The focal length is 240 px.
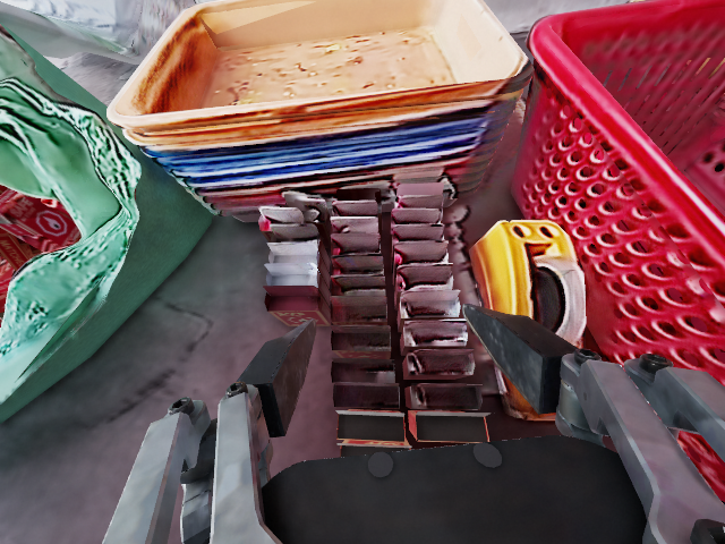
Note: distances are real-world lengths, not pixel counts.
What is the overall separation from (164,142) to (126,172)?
0.055 m

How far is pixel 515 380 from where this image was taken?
0.086m

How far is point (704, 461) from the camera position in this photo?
7.78 inches

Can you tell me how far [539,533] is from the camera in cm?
3.3

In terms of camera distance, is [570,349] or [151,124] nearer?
[570,349]

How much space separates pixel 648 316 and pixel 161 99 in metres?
0.568

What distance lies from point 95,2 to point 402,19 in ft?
2.621

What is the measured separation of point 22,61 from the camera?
26.7 cm

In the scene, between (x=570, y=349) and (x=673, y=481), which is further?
(x=570, y=349)

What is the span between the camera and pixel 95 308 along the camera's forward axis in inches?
10.07

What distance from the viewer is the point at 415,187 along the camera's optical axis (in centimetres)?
31.7

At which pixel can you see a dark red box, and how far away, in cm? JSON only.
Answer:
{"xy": [426, 368], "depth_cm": 23.7}

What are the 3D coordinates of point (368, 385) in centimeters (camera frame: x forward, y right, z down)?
(23.4, 0.6, 11.1)

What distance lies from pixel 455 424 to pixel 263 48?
0.613m

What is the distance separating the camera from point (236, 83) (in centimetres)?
36.9

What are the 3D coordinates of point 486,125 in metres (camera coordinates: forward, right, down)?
(0.243, 0.125, -0.148)

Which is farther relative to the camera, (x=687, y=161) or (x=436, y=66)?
(x=687, y=161)

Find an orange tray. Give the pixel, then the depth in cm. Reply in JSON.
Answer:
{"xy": [296, 57], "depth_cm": 39.1}

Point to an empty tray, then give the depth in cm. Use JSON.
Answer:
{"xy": [492, 104], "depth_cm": 22.5}

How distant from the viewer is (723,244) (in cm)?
14.4
